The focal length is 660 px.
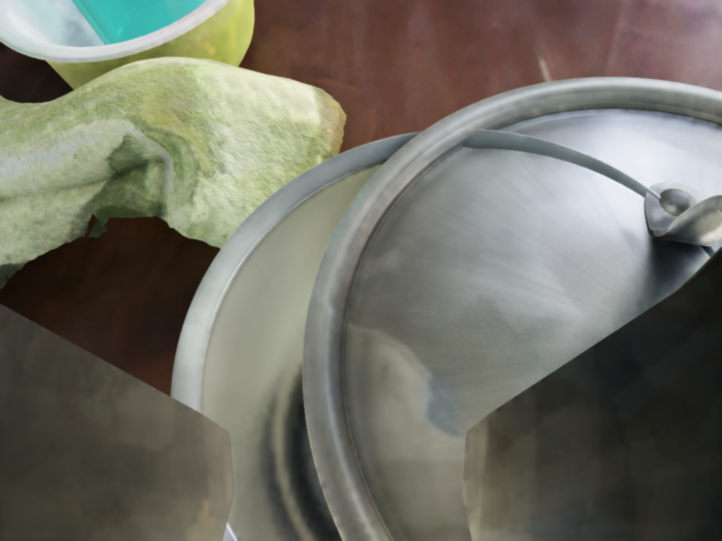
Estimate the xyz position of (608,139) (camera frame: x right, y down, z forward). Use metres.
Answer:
(0.077, -0.041, 0.207)

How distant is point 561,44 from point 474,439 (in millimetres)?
288

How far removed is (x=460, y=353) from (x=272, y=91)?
15.5 cm

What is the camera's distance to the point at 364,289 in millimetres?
184

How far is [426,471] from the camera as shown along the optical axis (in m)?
0.16

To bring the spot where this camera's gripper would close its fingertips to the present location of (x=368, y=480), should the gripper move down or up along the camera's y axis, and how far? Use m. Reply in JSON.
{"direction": "down", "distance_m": 0.022}

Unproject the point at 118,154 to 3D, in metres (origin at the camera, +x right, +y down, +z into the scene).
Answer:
(-0.090, -0.043, 0.248)

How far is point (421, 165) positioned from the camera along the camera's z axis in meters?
0.20

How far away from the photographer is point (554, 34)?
0.34m

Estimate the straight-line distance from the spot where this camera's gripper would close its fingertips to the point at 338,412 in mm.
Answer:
63

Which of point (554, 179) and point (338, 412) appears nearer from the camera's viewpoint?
point (338, 412)

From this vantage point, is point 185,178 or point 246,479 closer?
point 246,479

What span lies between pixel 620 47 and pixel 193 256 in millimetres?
229

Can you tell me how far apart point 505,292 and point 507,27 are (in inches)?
8.35

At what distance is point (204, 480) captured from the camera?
8.4cm

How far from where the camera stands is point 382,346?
175mm

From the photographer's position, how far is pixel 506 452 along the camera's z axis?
0.07 m

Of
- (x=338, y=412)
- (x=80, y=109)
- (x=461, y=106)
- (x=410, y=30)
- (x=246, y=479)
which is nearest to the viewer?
(x=338, y=412)

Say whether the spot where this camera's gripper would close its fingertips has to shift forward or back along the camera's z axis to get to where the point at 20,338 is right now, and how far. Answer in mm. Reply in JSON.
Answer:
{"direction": "back", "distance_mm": 60}

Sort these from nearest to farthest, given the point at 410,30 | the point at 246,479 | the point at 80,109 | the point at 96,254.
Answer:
the point at 246,479
the point at 80,109
the point at 96,254
the point at 410,30

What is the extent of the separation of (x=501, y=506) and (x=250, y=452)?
146 millimetres

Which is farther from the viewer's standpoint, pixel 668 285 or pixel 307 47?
pixel 307 47

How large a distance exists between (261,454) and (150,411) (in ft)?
0.54

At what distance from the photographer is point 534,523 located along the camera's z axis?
65 millimetres

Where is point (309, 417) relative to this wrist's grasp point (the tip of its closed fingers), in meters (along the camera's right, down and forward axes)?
(-0.011, 0.007, 0.061)

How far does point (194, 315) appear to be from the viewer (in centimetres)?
18.7

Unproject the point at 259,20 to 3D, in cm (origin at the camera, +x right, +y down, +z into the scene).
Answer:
(-5.5, -13.5, 35.9)
